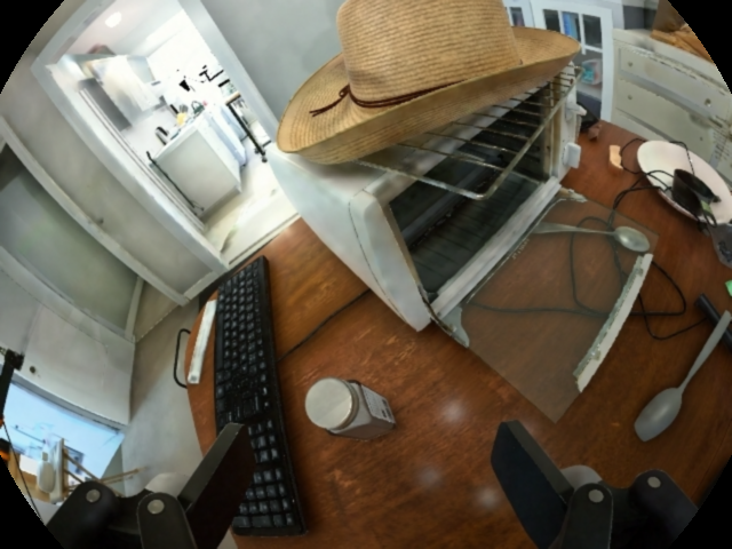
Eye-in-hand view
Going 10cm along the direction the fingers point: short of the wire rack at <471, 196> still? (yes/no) No.
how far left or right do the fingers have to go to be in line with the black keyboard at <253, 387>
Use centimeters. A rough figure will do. left: 16
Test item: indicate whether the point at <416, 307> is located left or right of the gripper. right
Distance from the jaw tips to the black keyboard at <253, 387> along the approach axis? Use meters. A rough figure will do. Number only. 0.23
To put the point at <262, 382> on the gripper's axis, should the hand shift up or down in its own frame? down
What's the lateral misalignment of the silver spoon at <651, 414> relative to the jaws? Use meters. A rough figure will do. right: 0.28
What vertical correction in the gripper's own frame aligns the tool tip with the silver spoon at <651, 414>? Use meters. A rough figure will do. down: 0.09
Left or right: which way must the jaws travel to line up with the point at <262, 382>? left
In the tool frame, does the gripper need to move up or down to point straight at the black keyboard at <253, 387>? down
